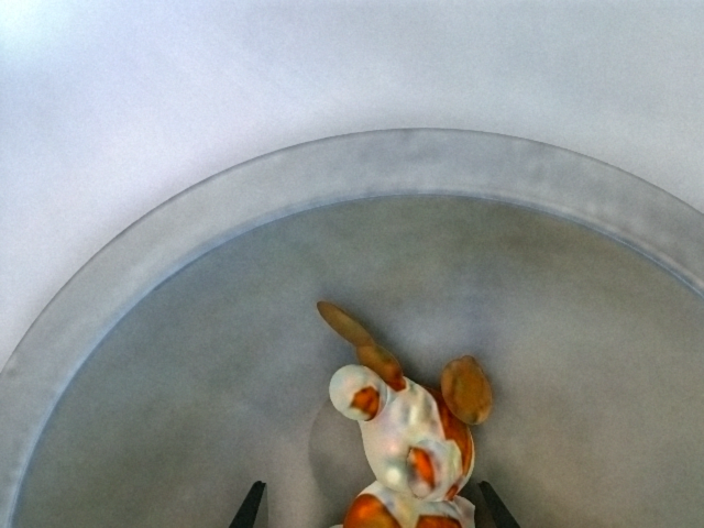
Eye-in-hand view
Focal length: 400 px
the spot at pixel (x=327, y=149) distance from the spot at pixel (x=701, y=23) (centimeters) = 6.4
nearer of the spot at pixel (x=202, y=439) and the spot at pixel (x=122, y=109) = spot at pixel (x=122, y=109)
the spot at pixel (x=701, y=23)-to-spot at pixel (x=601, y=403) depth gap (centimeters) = 3.6
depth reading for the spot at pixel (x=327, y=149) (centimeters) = 6.5
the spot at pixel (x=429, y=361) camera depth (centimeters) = 12.4
